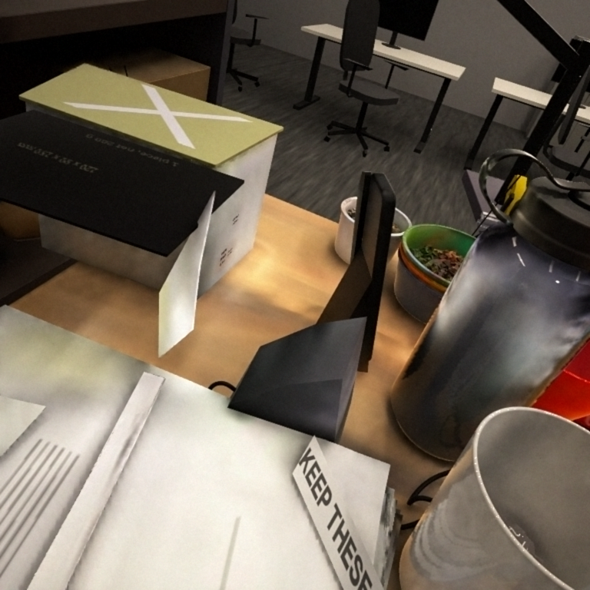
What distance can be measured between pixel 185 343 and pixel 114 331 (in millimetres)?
58

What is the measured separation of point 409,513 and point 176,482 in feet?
0.552

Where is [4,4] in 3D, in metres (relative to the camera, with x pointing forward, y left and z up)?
(0.591, 0.371, 0.370)

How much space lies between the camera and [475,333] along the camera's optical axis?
29.0 centimetres

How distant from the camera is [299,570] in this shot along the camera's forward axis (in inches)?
8.83

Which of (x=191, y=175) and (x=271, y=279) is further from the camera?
(x=271, y=279)

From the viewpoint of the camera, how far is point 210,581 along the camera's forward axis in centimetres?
20.6

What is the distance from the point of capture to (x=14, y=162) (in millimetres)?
279

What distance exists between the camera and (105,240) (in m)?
0.412

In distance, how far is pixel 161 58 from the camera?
1022 mm

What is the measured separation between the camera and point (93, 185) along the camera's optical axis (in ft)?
0.920

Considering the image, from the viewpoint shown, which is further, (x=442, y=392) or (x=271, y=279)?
(x=271, y=279)

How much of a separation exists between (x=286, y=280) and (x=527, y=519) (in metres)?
0.300

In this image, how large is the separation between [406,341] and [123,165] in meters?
0.302

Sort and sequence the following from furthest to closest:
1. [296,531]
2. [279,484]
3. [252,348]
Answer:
[252,348], [279,484], [296,531]

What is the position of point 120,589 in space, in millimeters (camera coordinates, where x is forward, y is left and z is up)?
(192, 72, -122)

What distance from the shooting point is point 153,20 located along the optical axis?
2.616 feet
